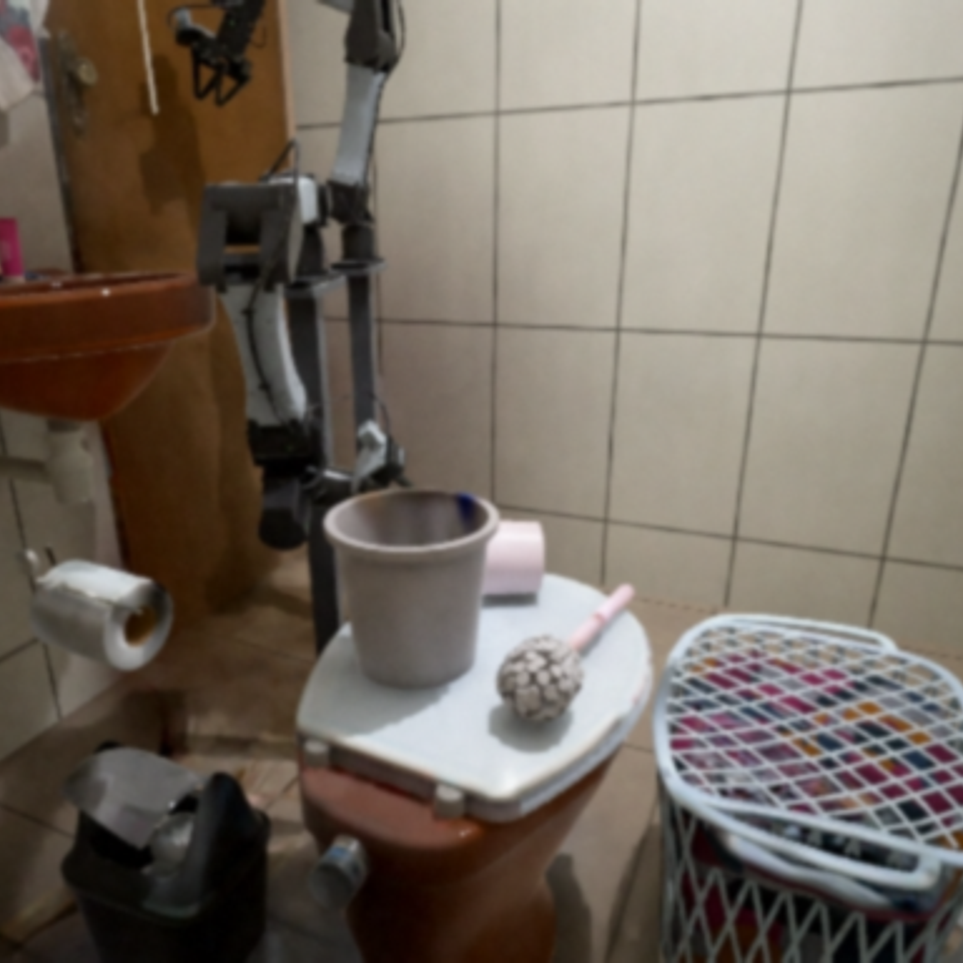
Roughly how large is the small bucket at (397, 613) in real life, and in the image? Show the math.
Real size: about 23.2 cm
Edge pixels: (411, 486), (411, 689)
Size in pixels = 689 - 486 = 203 px
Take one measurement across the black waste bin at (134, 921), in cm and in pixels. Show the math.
Real size: about 23.3 cm
Edge pixels: (68, 851), (268, 851)
Size in pixels = 268 - 68 = 200 px
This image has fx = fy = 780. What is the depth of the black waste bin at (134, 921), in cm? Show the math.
Distance = focal length * real size / size in pixels = 780 * 23.3 / 200 = 90.9 cm
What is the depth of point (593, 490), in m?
1.902
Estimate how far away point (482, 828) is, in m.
0.695
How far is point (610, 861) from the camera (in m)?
1.134
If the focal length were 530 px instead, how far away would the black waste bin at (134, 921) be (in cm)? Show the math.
Distance = focal length * real size / size in pixels = 530 * 23.3 / 200 = 61.7 cm
